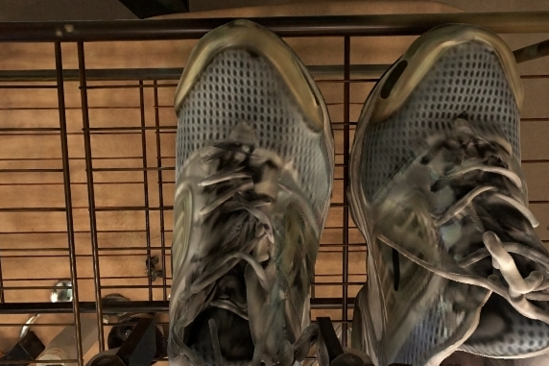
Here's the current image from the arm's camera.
Distance from the jaw tips to the shoe rack at [299, 25] along the approach axis? Measure in cm.
Answer: 5.9cm
To aim at the shoe rack at [299, 25], must I shift up or down in what my camera sees?
Answer: up
Along the gripper's pointing direction, would the surface at [114, 199] lie beyond a 80cm advance? Write 1 for yes and 0 for no.
Answer: 0
What's the straight-line gap from fingertip to the surface at [437, 89]? Measure in cm.
Answer: 17.7cm
Forward distance along the tool axis, fingertips to the surface at [255, 24]? Measure in cm.
Answer: 1.4cm
I'd like to know the vertical offset, gripper frame, from my fingers' line to the surface at [255, 24]. Measure in cm.
Answer: up 16.8cm
Must the end effector translate rightward to align with the shoe rack at [299, 25]? Write 1 for yes and 0 for no.
Answer: 1
